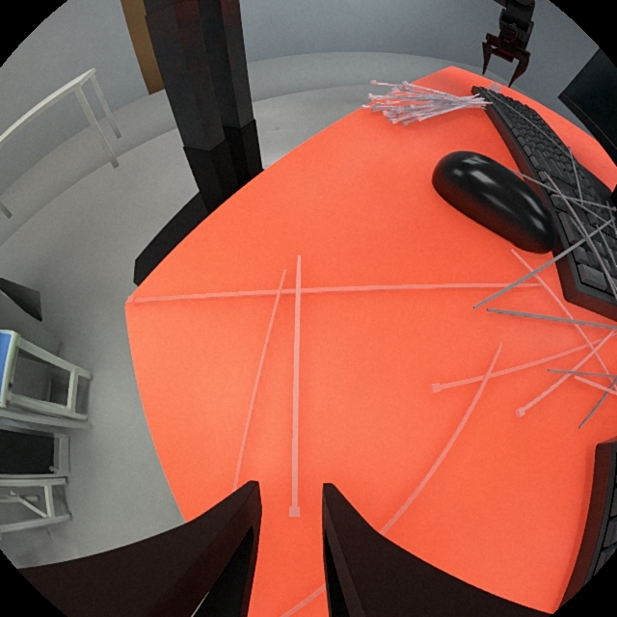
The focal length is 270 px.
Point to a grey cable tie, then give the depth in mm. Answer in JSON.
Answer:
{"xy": [544, 316], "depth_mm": 122}

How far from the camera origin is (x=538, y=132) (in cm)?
21.5

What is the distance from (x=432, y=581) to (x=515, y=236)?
0.20 metres

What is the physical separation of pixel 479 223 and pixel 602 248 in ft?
0.45

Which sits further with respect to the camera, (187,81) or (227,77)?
(227,77)

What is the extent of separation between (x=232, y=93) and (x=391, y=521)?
1.964ft

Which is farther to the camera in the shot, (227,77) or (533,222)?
(227,77)

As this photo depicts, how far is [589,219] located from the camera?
14.7cm

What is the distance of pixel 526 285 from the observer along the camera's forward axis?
0.14 m

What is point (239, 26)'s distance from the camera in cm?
26.9

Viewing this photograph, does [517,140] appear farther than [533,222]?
Yes

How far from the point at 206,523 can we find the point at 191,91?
497mm

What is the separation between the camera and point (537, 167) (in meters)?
0.18

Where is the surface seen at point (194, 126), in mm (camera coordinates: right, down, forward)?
(-203, -323, 373)

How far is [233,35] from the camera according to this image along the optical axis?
0.28 m

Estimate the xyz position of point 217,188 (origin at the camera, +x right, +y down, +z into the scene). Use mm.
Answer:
(-191, -252, 506)

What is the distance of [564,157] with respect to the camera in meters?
0.19

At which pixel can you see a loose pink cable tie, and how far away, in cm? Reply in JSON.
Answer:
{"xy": [293, 509], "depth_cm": 8.8}

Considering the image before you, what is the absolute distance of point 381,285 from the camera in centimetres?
13.3

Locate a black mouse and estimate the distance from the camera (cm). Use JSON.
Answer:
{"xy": [482, 202], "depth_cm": 14.2}
